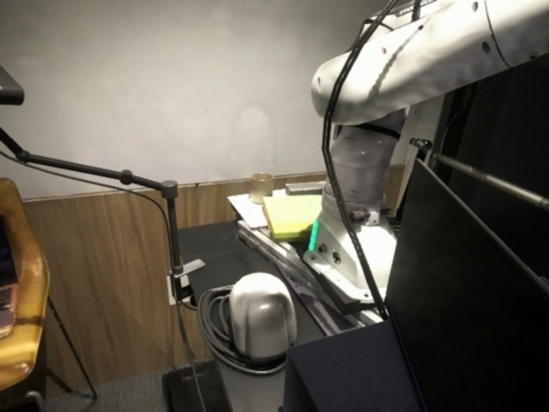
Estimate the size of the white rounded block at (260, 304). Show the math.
True size ~ 14.7 cm
Edges: (256, 272), (269, 360)
Size in pixels = sqrt((269 - 256)**2 + (360 - 272)**2) = 89 px
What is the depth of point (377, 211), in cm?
62.8
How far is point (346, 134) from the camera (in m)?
0.649
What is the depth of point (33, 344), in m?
0.792
